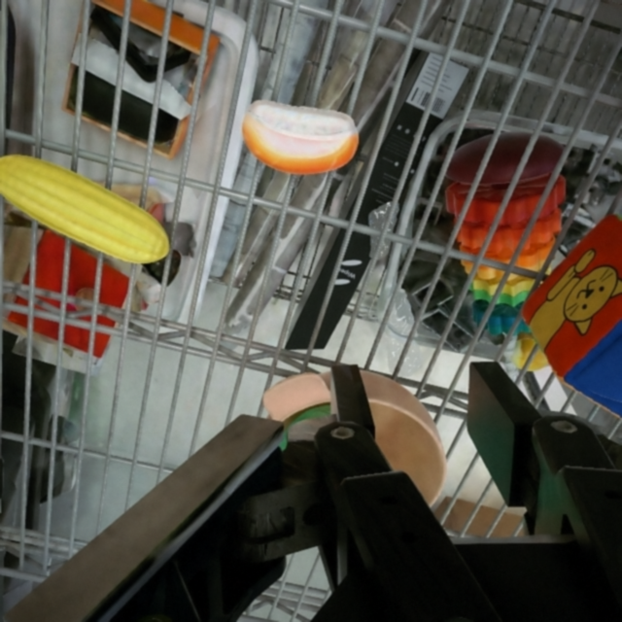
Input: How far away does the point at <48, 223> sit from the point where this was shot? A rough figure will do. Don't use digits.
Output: thirty-two centimetres
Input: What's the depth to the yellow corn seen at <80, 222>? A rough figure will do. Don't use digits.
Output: thirty-two centimetres
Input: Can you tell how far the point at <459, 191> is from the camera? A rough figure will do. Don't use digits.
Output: seventy-eight centimetres
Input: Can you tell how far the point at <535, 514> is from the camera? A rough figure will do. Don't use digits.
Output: thirteen centimetres
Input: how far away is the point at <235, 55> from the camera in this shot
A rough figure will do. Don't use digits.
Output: sixty-nine centimetres
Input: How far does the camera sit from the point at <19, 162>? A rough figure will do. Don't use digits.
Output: thirty-two centimetres
